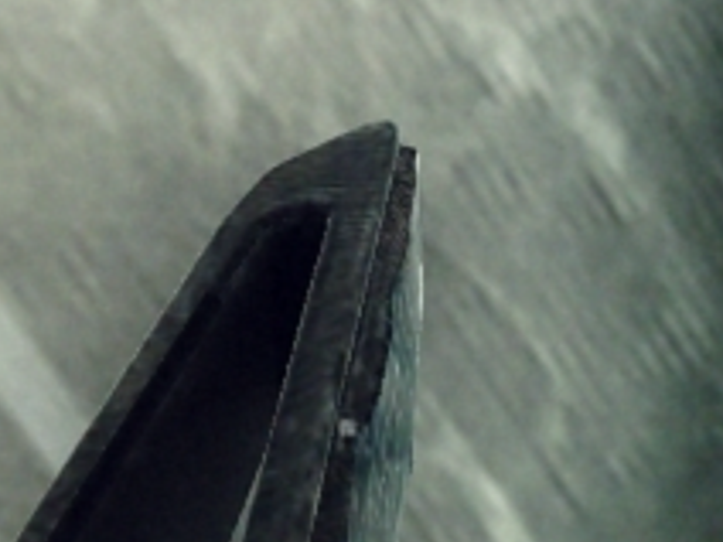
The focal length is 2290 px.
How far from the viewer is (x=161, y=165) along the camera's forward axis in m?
0.152

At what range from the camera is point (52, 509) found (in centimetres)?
9.4

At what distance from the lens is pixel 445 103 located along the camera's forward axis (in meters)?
0.156

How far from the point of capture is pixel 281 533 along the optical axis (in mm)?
92

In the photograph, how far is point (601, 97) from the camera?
159 mm

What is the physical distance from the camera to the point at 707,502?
16.3cm

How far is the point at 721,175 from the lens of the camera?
162mm

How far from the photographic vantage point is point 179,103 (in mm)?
152

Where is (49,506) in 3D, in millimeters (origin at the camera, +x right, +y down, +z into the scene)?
(-12, 9, 94)

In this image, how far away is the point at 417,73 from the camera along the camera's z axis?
0.156 metres

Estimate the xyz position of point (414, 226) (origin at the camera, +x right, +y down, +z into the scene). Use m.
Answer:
(0.003, -0.002, 0.116)
